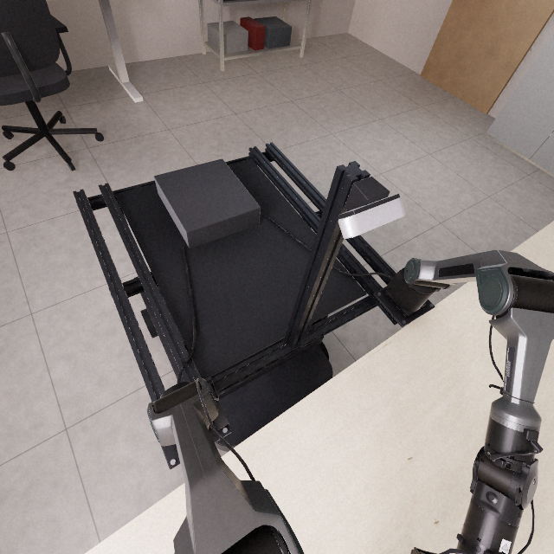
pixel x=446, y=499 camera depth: 0.61 metres
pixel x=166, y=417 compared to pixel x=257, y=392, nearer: pixel x=166, y=417
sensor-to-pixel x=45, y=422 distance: 1.27 metres
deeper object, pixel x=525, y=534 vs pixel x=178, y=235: pixel x=178, y=235
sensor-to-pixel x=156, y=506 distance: 0.56 metres
